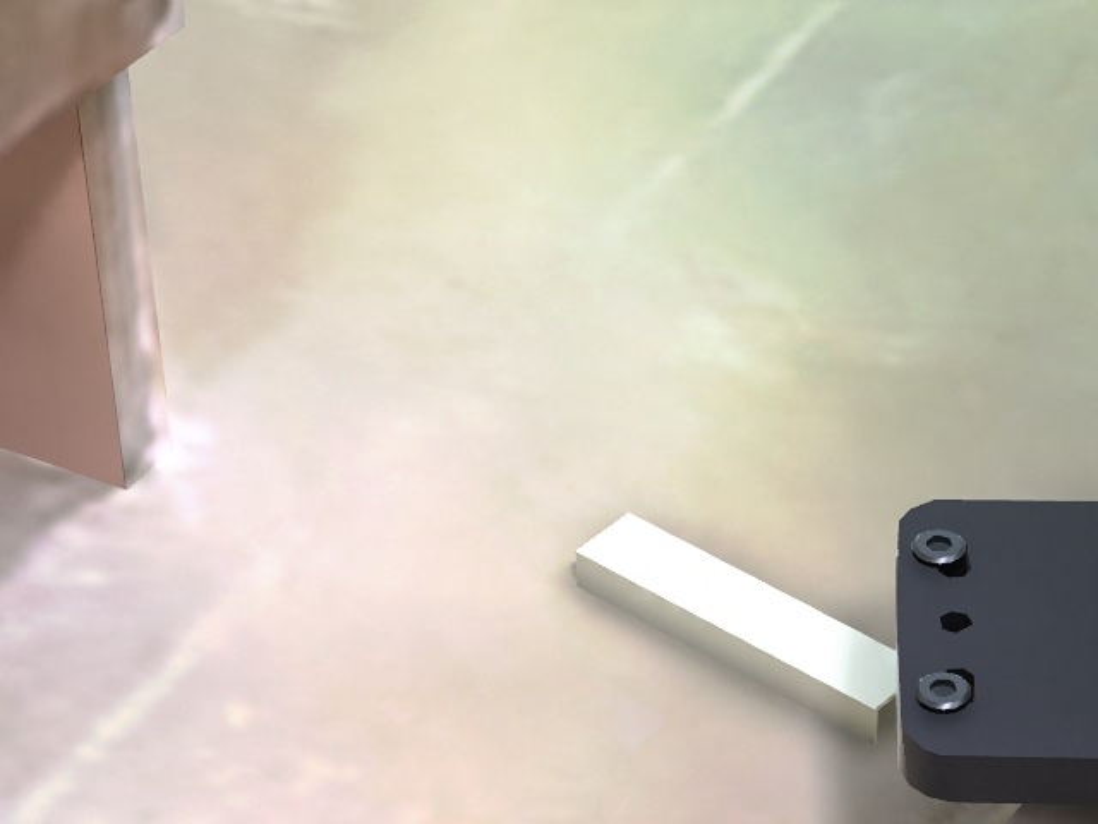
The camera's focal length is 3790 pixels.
The width of the small white block at pixel (647, 584) is 19 millimetres.
Measured from the camera, the small white block at pixel (647, 584) is 740 millimetres away.
